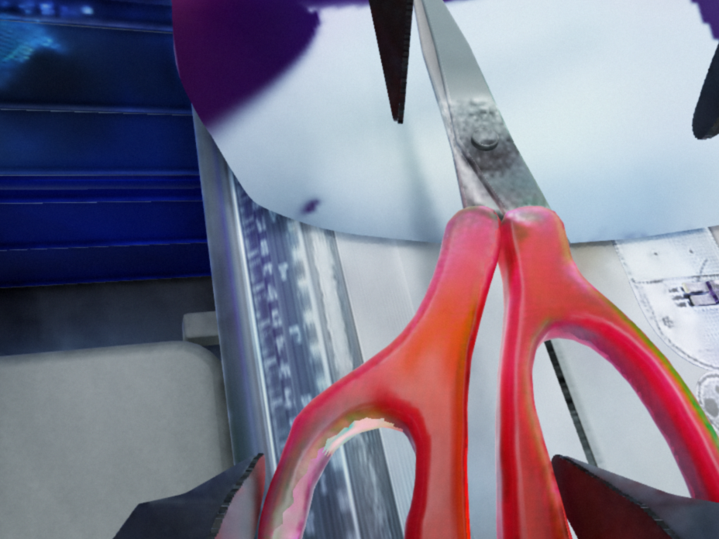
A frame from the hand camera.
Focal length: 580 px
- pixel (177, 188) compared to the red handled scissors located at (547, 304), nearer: The red handled scissors located at (547, 304)
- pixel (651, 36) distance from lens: 14.1 in
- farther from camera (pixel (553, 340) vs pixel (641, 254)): Pixel (641, 254)
